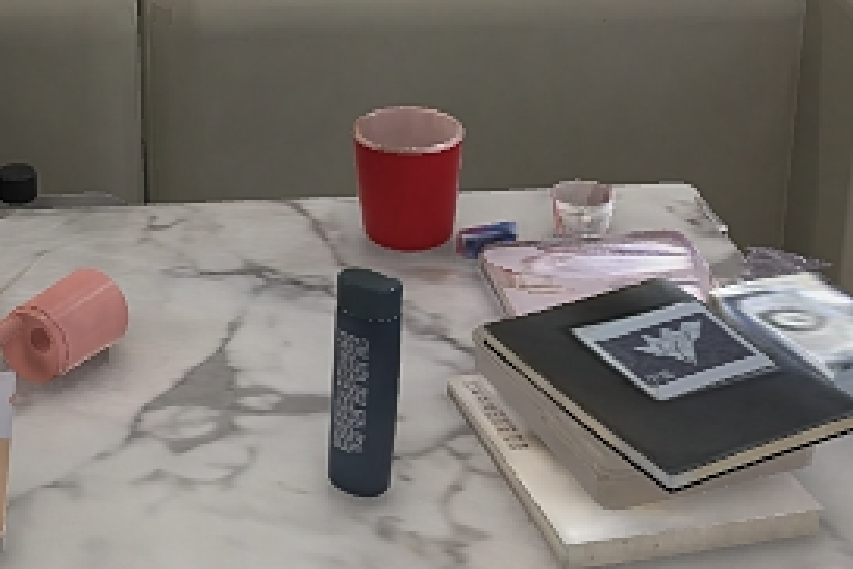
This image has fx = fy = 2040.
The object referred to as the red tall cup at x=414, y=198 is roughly 110 mm long.
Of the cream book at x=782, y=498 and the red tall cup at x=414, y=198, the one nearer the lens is the cream book.
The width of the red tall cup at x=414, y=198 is 72 mm.
